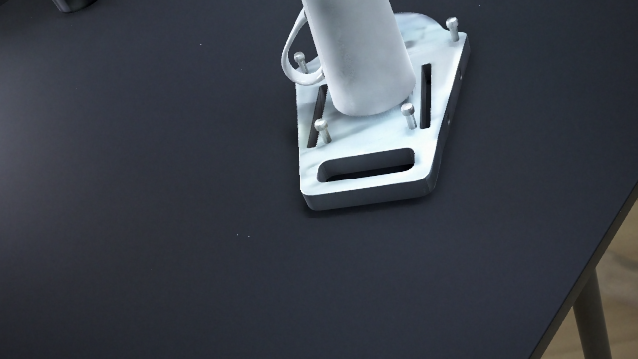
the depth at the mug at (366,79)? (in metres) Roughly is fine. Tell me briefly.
The mug at (366,79) lies at roughly 0.57 meters from the camera.
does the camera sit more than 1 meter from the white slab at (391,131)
no
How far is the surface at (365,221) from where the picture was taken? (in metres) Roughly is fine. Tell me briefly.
The depth of the surface at (365,221) is 0.53 meters.
